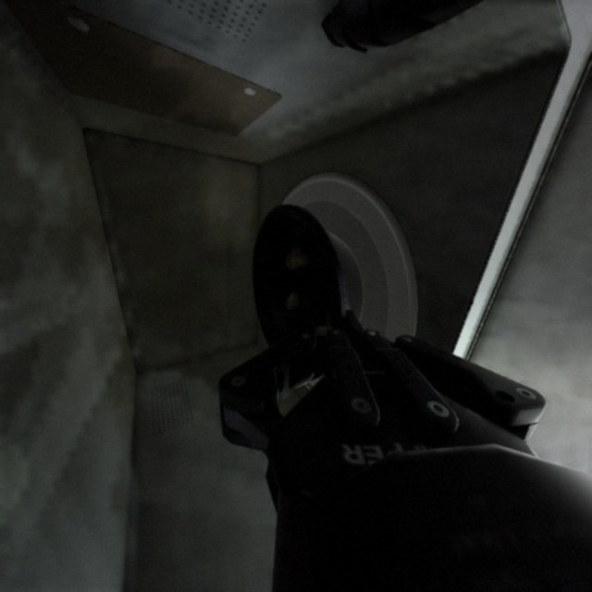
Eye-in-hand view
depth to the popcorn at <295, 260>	26.4 cm.
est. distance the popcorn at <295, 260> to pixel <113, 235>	25.0 cm.
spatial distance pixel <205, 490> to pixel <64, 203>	28.4 cm.
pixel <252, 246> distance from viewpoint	40.0 cm.
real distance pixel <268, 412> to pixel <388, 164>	19.5 cm.
